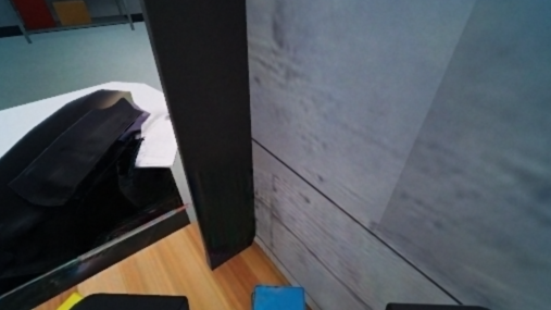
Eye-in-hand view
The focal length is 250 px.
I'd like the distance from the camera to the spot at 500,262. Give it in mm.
That's 73 mm.
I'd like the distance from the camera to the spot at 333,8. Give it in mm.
That's 83 mm.
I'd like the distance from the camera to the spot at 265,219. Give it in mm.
That's 200 mm.
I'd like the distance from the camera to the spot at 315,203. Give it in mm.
That's 136 mm.
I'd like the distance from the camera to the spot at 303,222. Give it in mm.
That's 154 mm.
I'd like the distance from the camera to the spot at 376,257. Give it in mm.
That's 114 mm.
